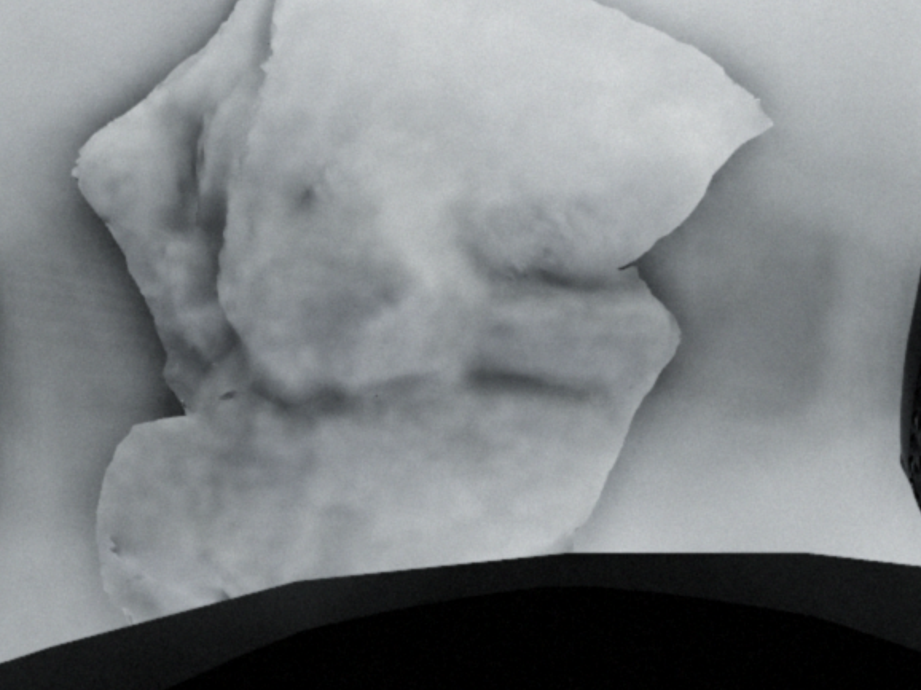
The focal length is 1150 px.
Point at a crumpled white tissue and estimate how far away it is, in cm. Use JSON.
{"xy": [344, 222], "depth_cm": 9.2}
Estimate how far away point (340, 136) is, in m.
0.092
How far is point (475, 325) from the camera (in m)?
0.102
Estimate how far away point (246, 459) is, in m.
0.100
